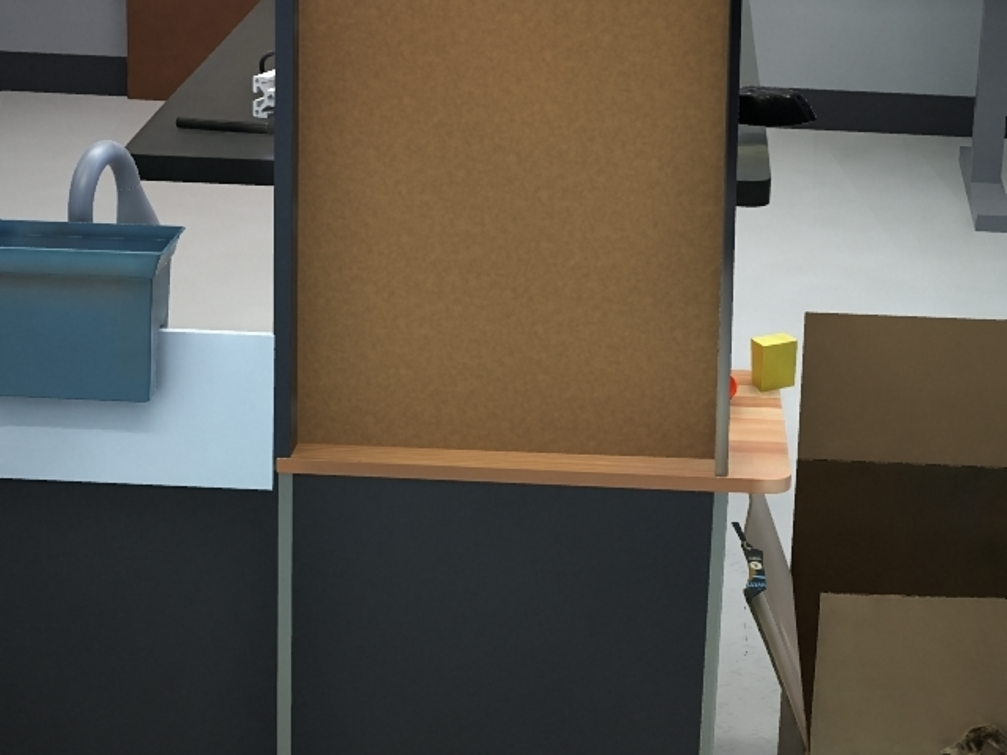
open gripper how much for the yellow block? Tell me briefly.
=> Looks like 0.04m.
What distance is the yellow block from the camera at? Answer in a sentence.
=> I'd estimate 2.28m.
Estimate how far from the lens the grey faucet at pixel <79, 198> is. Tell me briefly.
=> Approximately 2.10m.
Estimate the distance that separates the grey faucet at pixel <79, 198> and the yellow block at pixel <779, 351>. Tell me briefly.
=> 0.60m
